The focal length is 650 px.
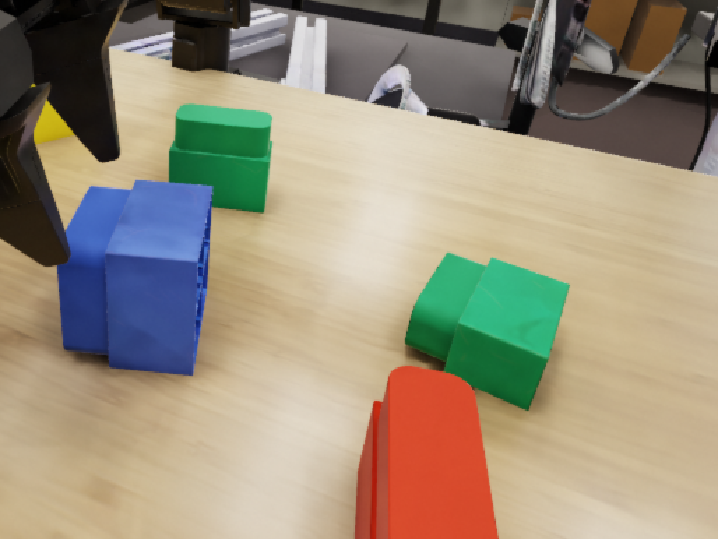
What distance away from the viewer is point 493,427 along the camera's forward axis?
30.2 centimetres

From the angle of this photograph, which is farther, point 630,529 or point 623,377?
point 623,377

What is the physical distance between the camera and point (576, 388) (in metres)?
0.333

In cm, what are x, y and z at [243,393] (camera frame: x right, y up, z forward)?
(-5.2, -5.3, 28.7)

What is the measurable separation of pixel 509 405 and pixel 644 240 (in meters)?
0.204

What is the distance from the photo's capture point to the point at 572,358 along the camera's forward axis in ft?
1.149

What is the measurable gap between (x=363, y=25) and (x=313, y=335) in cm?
89.8

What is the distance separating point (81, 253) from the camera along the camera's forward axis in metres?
0.249

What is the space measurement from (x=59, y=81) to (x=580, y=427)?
27.9 centimetres

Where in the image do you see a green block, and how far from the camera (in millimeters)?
(489, 337), 301 millimeters

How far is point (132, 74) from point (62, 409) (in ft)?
1.360

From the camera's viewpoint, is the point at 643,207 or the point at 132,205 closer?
the point at 132,205

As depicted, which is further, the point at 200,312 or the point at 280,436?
the point at 200,312

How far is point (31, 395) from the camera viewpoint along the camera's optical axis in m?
0.261

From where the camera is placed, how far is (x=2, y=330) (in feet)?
0.938

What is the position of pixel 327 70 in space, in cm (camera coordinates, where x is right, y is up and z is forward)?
(-4.4, 27.0, 85.0)

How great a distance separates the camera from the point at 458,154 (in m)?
0.534

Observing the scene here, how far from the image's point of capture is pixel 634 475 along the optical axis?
29.7 centimetres
